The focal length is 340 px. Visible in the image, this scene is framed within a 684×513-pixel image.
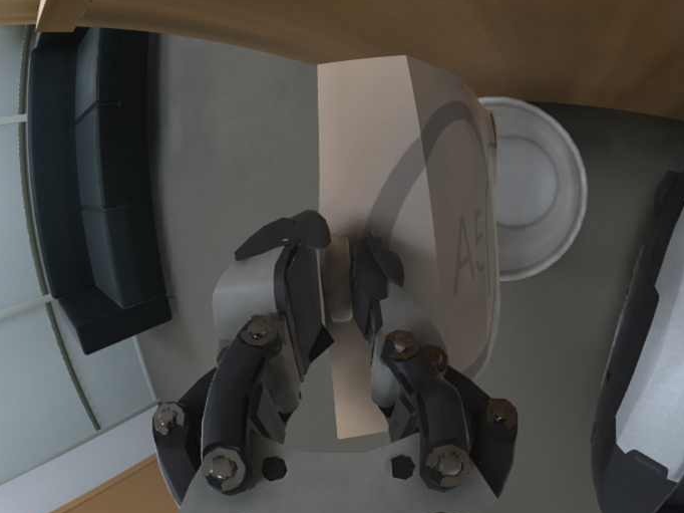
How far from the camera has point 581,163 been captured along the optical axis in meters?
0.366

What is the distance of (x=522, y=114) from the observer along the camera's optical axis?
435 millimetres

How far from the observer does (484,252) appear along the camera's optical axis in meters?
0.187

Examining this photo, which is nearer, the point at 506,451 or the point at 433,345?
the point at 506,451

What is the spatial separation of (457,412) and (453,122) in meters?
0.136

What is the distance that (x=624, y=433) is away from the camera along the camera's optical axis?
33.0 centimetres

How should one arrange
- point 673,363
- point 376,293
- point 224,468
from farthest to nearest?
point 673,363, point 376,293, point 224,468

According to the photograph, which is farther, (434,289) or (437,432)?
(434,289)

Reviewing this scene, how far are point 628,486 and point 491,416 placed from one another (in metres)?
0.583

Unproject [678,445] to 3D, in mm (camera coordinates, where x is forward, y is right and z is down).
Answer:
(254, 472, 269)

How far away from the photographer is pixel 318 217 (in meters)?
0.099

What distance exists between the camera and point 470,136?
0.559ft

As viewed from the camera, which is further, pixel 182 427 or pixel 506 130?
pixel 506 130

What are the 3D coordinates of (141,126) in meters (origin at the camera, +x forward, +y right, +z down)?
(1.378, -0.978, -0.625)

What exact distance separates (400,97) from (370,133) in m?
0.019

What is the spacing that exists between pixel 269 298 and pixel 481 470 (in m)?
0.066

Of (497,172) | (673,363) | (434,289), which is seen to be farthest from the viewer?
(497,172)

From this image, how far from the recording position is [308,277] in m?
0.101

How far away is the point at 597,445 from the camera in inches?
16.03

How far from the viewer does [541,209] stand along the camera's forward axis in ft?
2.077

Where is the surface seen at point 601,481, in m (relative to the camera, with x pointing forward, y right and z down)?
(0.358, 0.426, 0.375)

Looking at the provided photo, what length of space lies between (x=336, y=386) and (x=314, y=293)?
58mm

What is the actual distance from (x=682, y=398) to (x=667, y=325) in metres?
0.108
